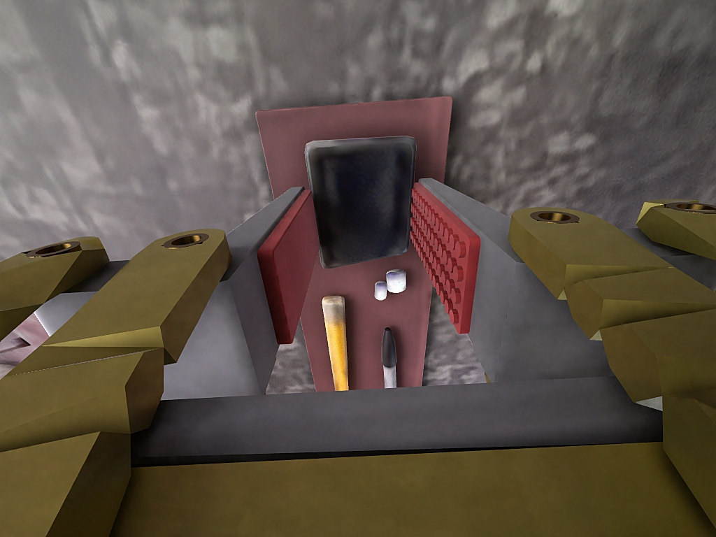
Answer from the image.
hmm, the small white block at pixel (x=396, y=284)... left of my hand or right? right
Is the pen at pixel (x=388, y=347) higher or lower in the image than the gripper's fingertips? lower
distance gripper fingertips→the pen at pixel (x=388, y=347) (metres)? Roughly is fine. 0.08
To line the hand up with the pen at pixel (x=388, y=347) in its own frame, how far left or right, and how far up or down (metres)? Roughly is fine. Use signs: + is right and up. [0.01, -0.08]
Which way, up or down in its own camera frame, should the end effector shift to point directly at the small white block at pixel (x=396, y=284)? down
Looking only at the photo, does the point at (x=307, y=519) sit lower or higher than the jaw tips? lower
